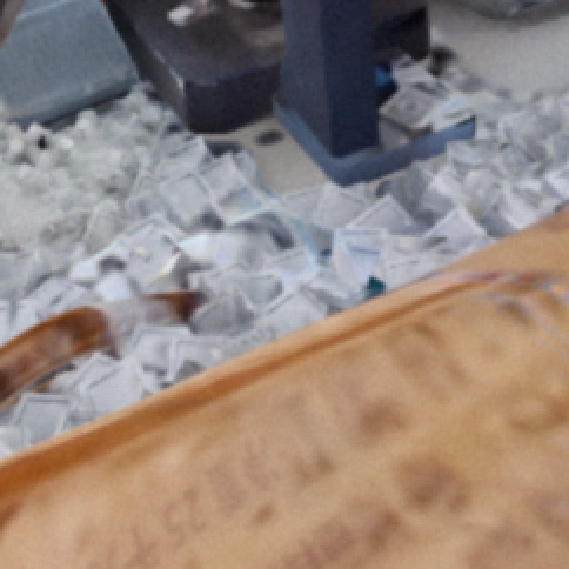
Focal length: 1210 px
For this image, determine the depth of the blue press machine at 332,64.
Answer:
approx. 18.4 inches
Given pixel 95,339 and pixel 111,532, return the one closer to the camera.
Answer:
pixel 111,532
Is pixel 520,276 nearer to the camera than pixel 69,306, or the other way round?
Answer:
pixel 520,276
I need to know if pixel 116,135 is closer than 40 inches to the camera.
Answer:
yes
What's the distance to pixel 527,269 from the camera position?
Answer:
approx. 13.2 inches
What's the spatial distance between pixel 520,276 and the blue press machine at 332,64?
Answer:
approx. 6.5 inches
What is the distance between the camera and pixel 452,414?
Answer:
approx. 11.6 inches
